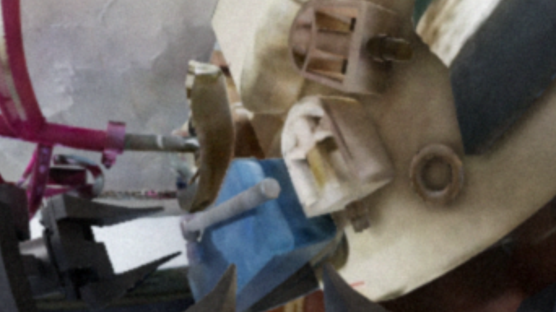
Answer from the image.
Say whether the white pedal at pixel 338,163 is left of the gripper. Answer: No
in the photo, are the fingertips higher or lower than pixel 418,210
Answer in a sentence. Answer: In the photo, the fingertips appear lower than pixel 418,210.
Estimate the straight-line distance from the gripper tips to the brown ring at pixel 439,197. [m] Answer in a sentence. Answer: The distance from the fingertips to the brown ring at pixel 439,197 is 0.099 meters.
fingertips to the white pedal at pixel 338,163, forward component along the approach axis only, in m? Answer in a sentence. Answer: Moving straight along its axis, the tool tip reaches the level of the white pedal at pixel 338,163 after 0.056 meters.
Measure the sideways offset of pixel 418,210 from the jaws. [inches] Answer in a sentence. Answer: Lining my fingers up with pixel 418,210 takes a sideways move of 3.5 inches right.
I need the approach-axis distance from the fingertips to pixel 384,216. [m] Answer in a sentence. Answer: Along the tool axis, pixel 384,216 sits beyond the tool tip by 0.048 meters.
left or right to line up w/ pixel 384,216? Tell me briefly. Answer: Measured against the claw, pixel 384,216 lies right.
